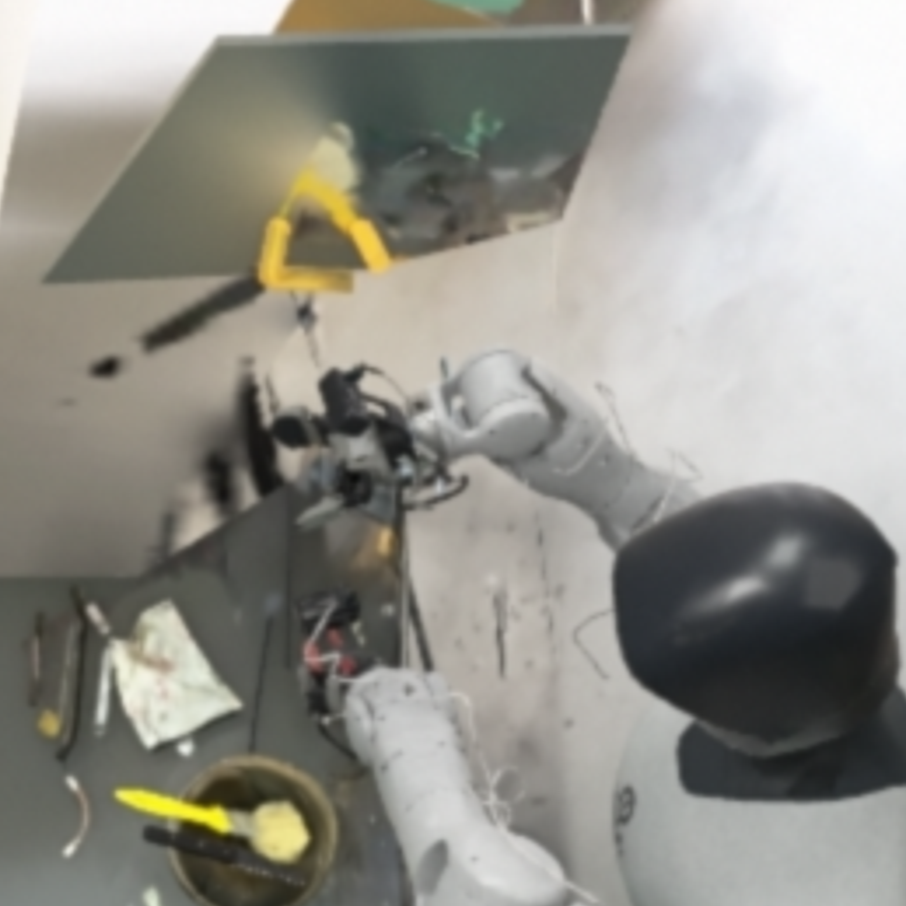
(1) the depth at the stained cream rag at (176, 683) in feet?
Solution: 6.1ft
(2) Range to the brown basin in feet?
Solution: 5.9ft
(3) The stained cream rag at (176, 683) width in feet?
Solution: 0.4ft
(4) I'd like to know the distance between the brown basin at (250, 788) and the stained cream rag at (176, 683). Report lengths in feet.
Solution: 0.5ft
